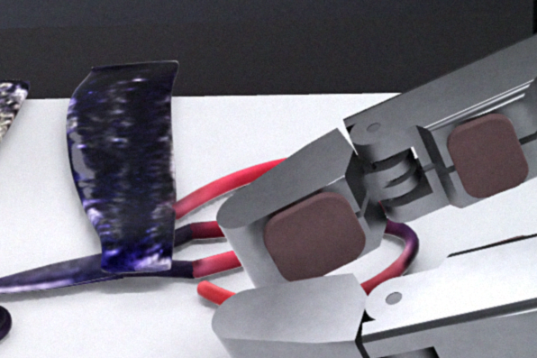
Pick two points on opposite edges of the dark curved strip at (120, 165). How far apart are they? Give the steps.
Actual span ≈ 4.7 cm
Edges: (70, 165), (175, 167)
Span in the image = √((175 - 70)² + (167 - 165)²) = 105 px
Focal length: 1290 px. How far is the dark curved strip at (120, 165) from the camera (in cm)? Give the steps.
Depth = focal length · actual span / span in the image = 1290 · 4.7 / 105 = 57.7 cm
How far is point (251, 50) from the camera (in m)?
2.135
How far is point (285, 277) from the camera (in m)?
0.438
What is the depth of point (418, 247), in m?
0.503
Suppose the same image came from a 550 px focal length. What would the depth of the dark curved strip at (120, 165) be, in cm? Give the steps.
Depth = focal length · actual span / span in the image = 550 · 4.7 / 105 = 24.6 cm
